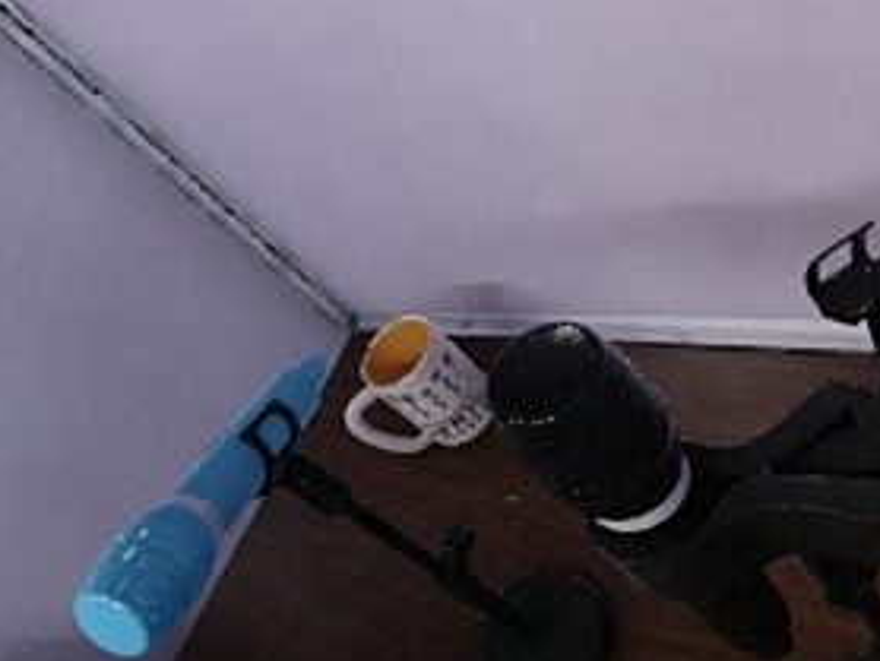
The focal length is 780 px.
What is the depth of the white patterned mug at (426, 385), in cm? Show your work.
Actual size ≈ 13.3 cm
Edges: (370, 442), (461, 351)
Size in the image = √((461 - 370)² + (442 - 351)²) = 129 px
Depth = focal length · actual size / size in the image = 780 · 13.3 / 129 = 80.4 cm
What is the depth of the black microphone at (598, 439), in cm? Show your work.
Actual size ≈ 4.4 cm
Edges: (538, 483), (661, 394)
Size in the image = √((661 - 538)² + (483 - 394)²) = 152 px
Depth = focal length · actual size / size in the image = 780 · 4.4 / 152 = 22.6 cm
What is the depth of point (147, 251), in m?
0.923
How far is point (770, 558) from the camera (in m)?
0.269
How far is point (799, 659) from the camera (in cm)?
51.1
